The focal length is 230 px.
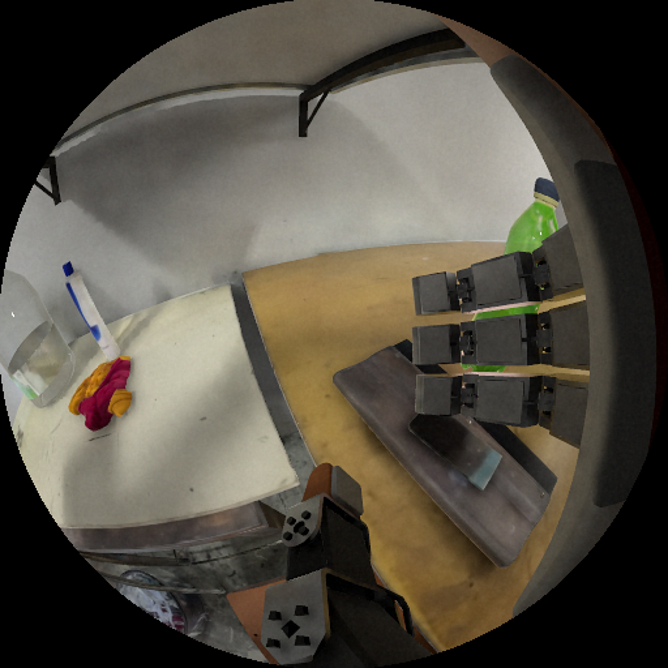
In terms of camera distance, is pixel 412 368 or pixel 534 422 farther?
pixel 412 368

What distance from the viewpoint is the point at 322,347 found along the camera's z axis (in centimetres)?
32.0

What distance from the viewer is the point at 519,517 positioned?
118mm

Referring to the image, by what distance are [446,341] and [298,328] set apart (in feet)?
0.80

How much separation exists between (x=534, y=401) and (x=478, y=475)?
4.17 inches

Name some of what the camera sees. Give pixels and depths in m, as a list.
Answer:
- red cloth (101, 418): 0.188 m
- yellow cloth (95, 380): 0.226 m
- long flat slab (532, 482): 0.139 m

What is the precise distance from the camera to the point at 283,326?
0.35 meters

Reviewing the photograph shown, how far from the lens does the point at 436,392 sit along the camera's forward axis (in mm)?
149

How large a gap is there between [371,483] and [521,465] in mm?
168

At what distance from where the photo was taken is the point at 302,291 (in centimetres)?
43.6

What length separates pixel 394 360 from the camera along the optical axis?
0.27m

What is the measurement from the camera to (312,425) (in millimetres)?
229

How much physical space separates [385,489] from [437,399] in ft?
0.34

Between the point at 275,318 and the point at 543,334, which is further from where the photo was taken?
the point at 275,318

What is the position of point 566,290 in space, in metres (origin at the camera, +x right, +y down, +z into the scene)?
(0.113, -0.021, 0.070)

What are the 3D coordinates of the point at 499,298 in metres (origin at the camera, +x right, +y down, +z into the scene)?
(0.101, -0.022, 0.115)

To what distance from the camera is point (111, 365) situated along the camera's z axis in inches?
9.97

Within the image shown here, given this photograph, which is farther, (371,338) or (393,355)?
(371,338)
